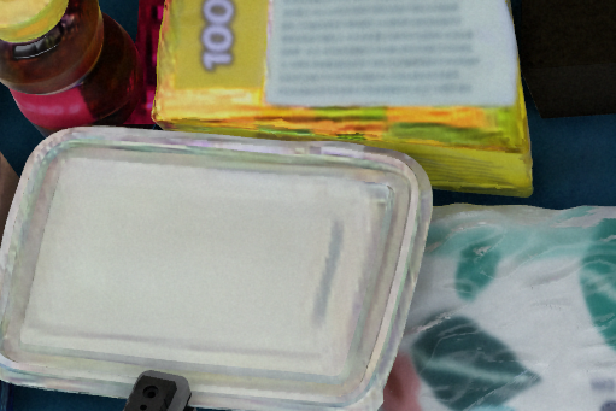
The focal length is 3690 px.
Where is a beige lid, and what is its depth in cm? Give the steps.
Position in the image: (141, 211)
Opposite edges: (1, 247), (414, 289)
Apparent span = sqrt((414 - 1)**2 + (289 - 247)**2) = 415 px
Physical span ~ 17.8 cm
Distance = focal length * physical span / apparent span = 3690 * 17.8 / 415 = 158.3 cm
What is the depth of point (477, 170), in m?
1.531
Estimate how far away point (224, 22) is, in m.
1.552
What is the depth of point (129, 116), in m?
1.587
